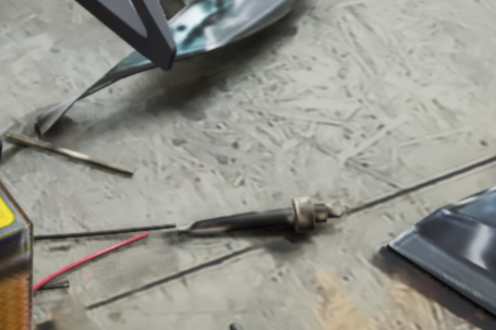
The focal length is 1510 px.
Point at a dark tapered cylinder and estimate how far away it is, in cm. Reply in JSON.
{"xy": [303, 208], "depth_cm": 85.0}
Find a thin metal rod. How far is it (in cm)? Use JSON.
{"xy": [105, 163], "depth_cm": 89.5}
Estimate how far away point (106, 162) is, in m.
0.90
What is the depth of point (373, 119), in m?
0.95
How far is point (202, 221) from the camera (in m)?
0.85
